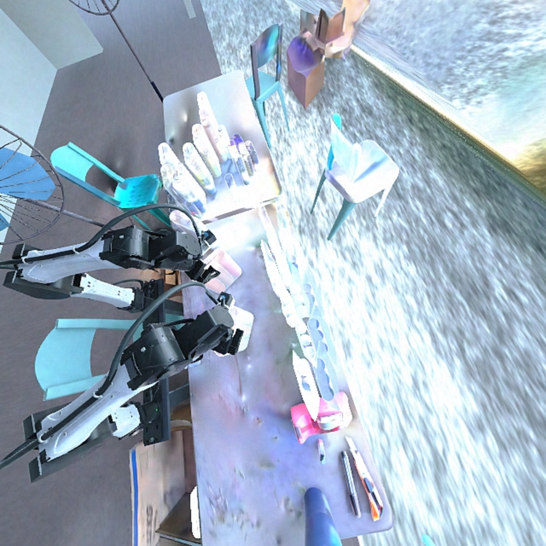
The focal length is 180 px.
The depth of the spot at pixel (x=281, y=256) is seventy centimetres.
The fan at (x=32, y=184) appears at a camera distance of sixty-seven centimetres.
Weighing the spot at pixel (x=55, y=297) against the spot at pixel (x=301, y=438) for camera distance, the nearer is the spot at pixel (x=55, y=297).
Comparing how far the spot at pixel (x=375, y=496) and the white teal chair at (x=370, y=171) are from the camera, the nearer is the spot at pixel (x=375, y=496).
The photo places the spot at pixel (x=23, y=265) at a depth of thirty-seven centimetres.
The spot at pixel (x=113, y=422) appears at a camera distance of forty centimetres.
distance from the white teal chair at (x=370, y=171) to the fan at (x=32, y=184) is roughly one hundred sixty-six centimetres
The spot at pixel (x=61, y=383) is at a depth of eighty centimetres.
